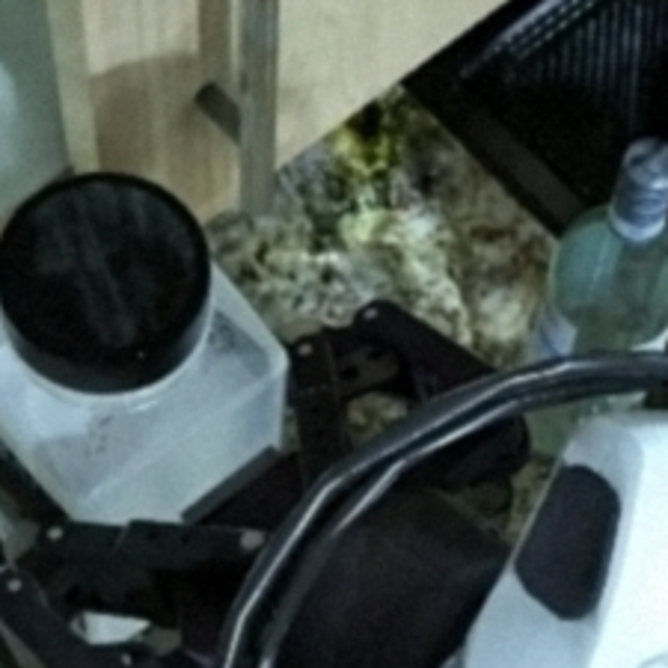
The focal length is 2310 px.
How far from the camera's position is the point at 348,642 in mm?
536

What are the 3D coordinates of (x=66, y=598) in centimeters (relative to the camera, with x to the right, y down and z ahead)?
(-7.0, 6.9, 60.3)

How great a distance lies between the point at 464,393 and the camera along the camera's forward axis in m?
0.492

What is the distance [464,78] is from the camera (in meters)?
1.490

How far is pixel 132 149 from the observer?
2.474 ft

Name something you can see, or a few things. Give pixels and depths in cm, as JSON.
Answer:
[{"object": "clear glass bottle", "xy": [627, 283], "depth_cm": 124.7}]

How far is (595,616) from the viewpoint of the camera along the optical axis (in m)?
0.485

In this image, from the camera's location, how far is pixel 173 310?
0.576 meters

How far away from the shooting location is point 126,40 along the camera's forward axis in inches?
27.49

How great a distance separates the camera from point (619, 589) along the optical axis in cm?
48.4

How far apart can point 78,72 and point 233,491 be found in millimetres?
165

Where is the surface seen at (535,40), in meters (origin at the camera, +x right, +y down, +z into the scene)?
(0.130, -0.188, 1.509)

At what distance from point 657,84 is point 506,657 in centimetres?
104.3
